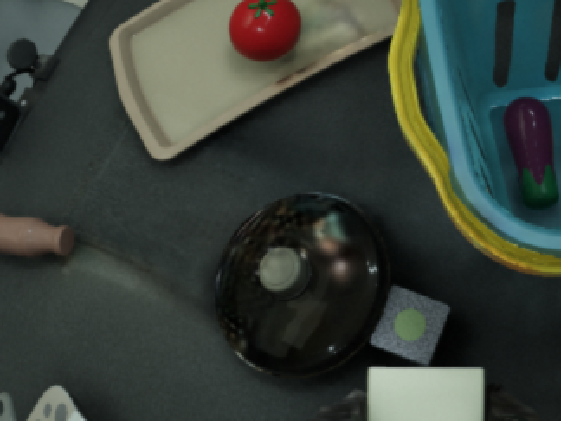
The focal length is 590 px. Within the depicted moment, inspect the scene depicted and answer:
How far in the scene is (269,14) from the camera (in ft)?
1.265

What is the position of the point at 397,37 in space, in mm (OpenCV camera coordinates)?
(51, -81, 263)

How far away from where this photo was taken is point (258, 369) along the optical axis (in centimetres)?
34.5

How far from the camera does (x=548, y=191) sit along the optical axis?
1.051 feet

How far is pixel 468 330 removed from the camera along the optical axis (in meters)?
0.331

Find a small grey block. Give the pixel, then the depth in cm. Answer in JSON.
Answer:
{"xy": [399, 333], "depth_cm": 32.1}

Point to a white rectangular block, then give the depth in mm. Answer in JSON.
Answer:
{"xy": [412, 413], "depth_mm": 171}

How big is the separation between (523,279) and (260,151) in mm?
195

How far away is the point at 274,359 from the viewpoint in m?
0.333

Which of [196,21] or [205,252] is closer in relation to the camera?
[205,252]

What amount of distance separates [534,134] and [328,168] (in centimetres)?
13.4

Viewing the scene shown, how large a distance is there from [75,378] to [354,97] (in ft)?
0.904

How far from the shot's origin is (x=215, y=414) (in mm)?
358

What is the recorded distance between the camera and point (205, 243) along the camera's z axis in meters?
0.396

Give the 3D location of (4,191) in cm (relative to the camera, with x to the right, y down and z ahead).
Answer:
(-23.5, -2.4, 46.5)

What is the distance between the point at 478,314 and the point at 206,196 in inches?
7.80

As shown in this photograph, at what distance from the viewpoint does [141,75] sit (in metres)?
0.455

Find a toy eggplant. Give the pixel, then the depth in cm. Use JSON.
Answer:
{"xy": [530, 137], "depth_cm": 32.7}

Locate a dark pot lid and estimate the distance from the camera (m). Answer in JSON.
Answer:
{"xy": [288, 321], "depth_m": 0.335}
